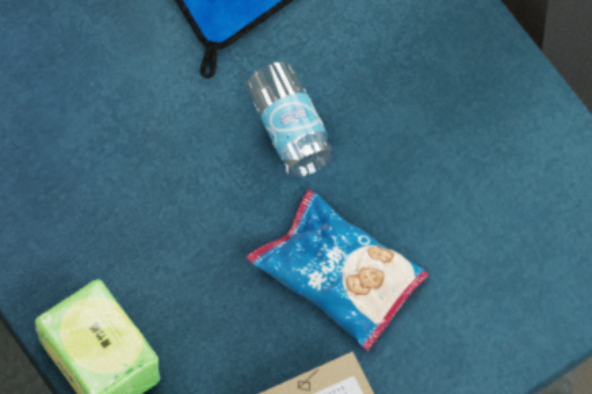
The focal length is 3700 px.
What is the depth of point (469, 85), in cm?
432.5
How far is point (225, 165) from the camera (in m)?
4.28
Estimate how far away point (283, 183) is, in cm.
427.2
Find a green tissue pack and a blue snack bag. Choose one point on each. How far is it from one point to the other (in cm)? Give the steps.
Green tissue pack: at (69, 335), depth ≈ 411.3 cm
Blue snack bag: at (371, 291), depth ≈ 417.3 cm
Gap across the image ≈ 33.9 cm
Depth gap = 417.3 - 411.3 = 6.0 cm
Straight-line distance = √(gap across the image² + depth gap²) = √(33.9² + 6.0²) = 34.4 cm
